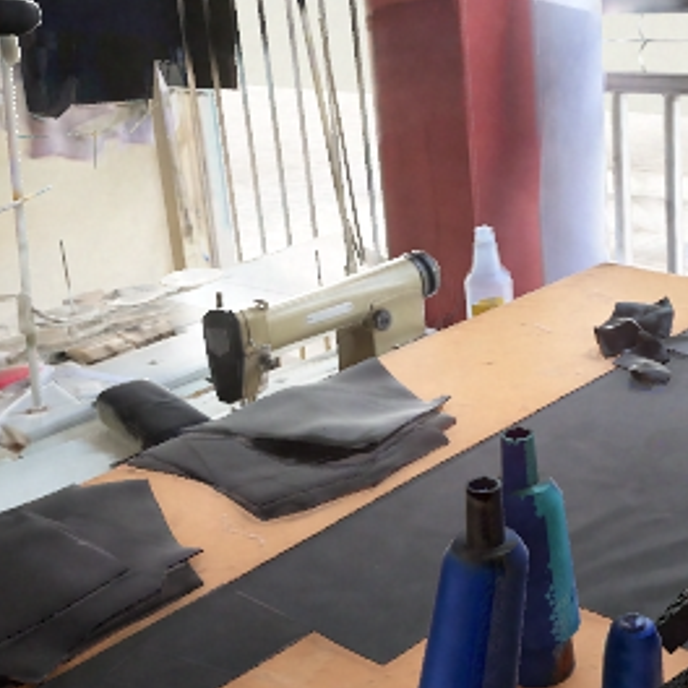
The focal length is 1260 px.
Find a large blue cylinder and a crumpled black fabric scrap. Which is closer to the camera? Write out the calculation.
Large blue cylinder: pixel (470, 603), depth ≈ 95.3 cm
Crumpled black fabric scrap: pixel (624, 321), depth ≈ 188.9 cm
Compare the depths: 95.3 < 188.9
Closer: large blue cylinder
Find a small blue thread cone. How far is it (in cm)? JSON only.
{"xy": [639, 652], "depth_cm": 98.0}
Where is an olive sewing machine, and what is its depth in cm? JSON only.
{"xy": [241, 353], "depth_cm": 193.8}
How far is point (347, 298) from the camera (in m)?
2.15
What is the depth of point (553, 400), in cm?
170.9
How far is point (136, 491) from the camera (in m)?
1.52
